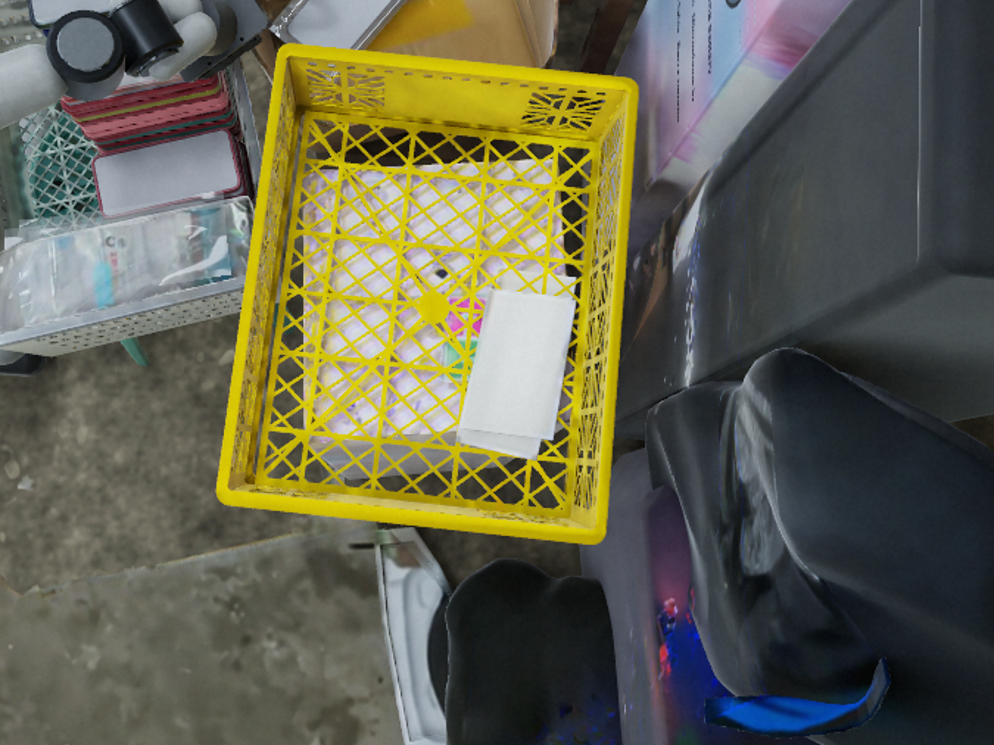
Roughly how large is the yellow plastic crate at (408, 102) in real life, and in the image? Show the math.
Real span ≈ 40.1 cm
Opposite edges: (409, 525), (458, 60)
Span in the image = √((458 - 409)² + (525 - 60)²) = 468 px
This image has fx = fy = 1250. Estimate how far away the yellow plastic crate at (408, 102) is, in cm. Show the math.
Depth = focal length · real span / span in the image = 1250 · 40.1 / 468 = 107.1 cm
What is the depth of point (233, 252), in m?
1.302
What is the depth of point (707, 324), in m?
1.307
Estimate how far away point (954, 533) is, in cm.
93.2
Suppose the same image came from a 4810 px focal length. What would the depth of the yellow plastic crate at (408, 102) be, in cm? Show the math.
Depth = focal length · real span / span in the image = 4810 · 40.1 / 468 = 412.1 cm
